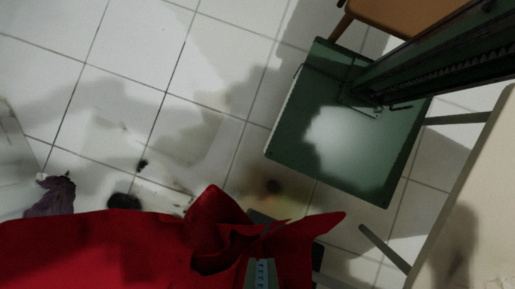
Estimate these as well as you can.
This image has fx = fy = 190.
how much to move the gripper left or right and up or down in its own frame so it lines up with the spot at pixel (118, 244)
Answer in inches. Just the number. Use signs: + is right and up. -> [-5.8, -1.5]
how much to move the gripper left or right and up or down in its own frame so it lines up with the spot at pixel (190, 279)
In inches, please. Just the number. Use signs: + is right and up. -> [-2.5, -2.1]
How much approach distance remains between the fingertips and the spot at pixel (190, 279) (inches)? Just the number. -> 3.1
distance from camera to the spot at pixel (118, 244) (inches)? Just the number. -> 7.6
